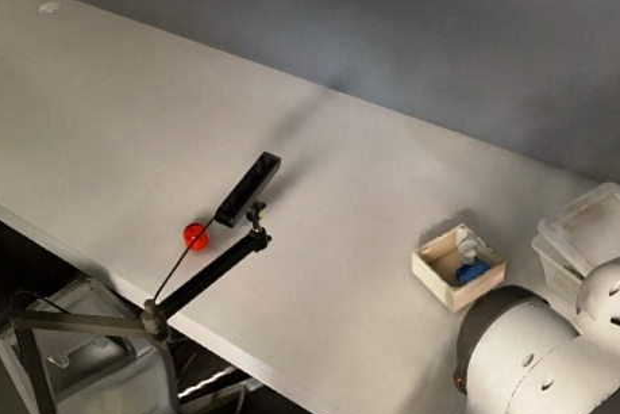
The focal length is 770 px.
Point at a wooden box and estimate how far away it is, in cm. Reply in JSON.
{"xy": [435, 269], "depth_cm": 158.4}
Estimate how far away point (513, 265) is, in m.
1.591
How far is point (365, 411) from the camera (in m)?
1.368
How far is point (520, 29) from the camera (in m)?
1.627
